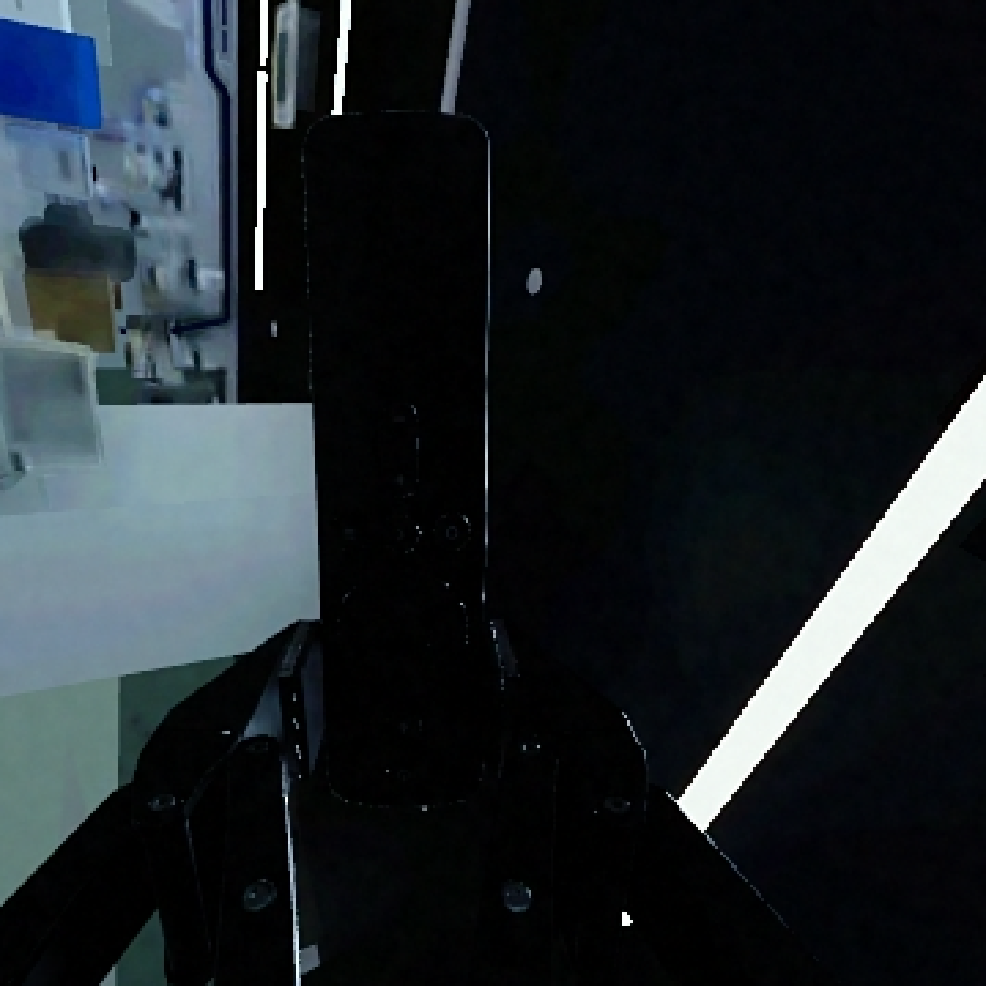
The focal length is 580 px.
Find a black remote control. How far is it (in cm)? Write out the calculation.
Position in the image: (393, 179)
Endpoints: (397, 110), (397, 807)
Size in pixels = 807 - 110 = 697 px
Actual size ≈ 14.6 cm
Distance from the camera = focal length × actual size / size in pixels = 580 × 14.6 / 697 = 12.1 cm
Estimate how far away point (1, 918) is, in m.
0.073
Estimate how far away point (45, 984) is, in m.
0.075
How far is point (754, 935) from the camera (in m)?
0.071
